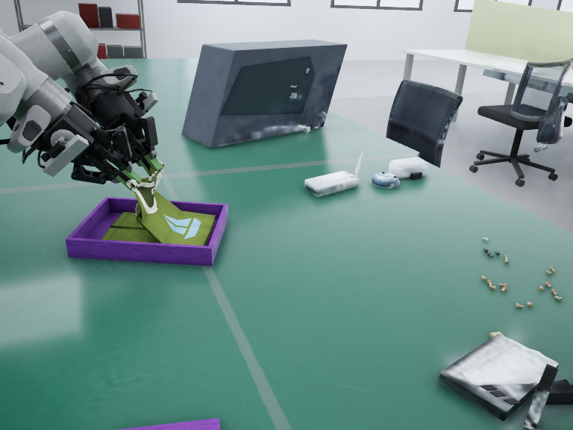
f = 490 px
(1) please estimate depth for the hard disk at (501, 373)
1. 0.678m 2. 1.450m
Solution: 1. 0.678m
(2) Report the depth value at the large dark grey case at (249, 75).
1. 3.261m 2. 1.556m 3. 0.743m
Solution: 2. 1.556m
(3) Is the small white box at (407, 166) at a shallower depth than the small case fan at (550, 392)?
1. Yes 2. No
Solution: 2. No
